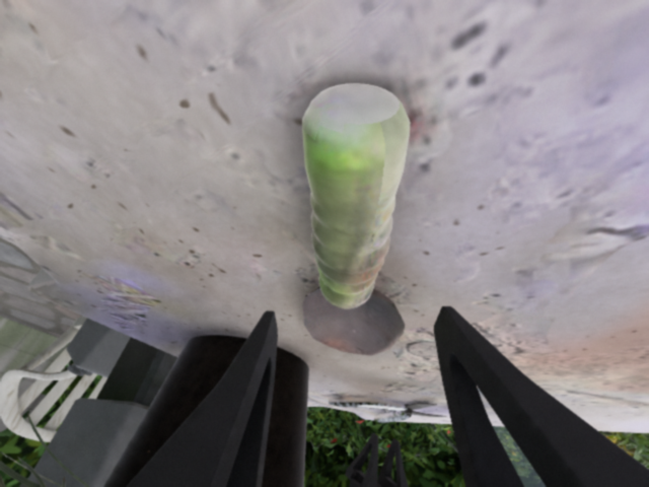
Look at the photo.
> Along the gripper's pointing direction, how far is the fingertip plane from point x=238, y=120, in inches?
2.4 in.
> Along the gripper's pointing direction, how far is the fingertip plane from point x=323, y=135, in inches?
0.8 in.
> Along the gripper's pointing direction, how far is the fingertip plane from point x=416, y=262, in inches?
2.5 in.
> Looking at the gripper, is point x=238, y=120 off to its left or its right?
Left.
> How far to the left or right of where the gripper is pointing is point x=416, y=262, in inches?
1.7 in to the right.
> Point x=323, y=135 on the left side of the tool? Reply YES or NO.
YES.
